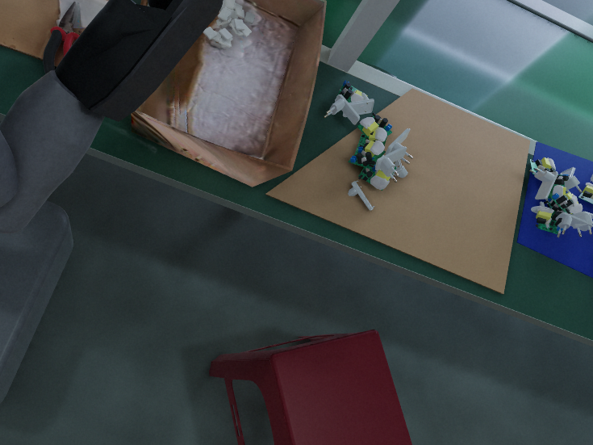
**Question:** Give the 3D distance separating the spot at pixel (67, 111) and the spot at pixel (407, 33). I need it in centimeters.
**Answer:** 81.2 cm

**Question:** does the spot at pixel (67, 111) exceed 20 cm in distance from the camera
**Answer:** Yep

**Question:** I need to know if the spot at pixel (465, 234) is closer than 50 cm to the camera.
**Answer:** Nope

